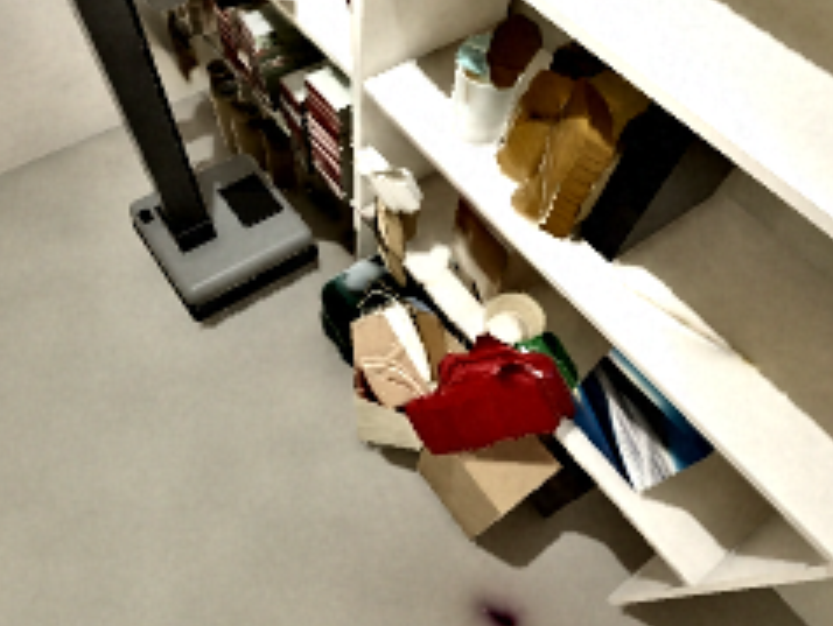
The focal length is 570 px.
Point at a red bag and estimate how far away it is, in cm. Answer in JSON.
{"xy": [470, 382], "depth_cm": 122.8}
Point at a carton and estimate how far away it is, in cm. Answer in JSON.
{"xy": [481, 477], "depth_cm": 132.6}
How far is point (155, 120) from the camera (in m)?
1.44
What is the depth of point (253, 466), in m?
1.72
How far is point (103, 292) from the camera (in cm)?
198.5
